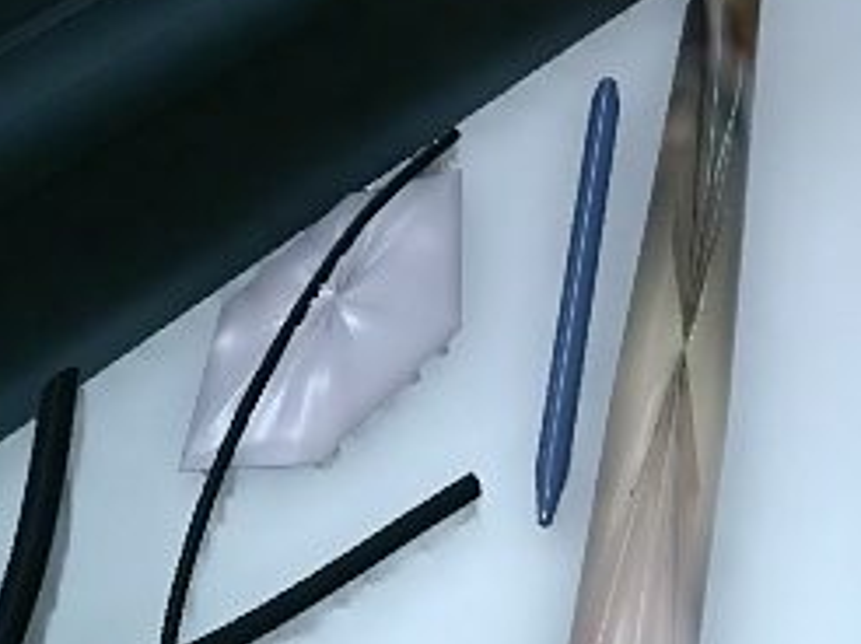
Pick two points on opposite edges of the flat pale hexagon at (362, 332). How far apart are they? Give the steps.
True span ≈ 1.9 cm
Edge pixels: (318, 297), (414, 374)
Span in the image = √((414 − 318)² + (374 − 297)²) = 123 px
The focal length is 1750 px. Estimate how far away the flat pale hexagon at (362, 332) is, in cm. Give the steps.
Distance = focal length × true span ÷ span in the image = 1750 × 1.9 ÷ 123 = 27.0 cm
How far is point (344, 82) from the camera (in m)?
0.267
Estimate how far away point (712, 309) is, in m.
0.273
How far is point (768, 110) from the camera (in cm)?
31.4
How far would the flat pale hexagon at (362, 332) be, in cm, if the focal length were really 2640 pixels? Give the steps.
Distance = focal length × true span ÷ span in the image = 2640 × 1.9 ÷ 123 = 40.8 cm
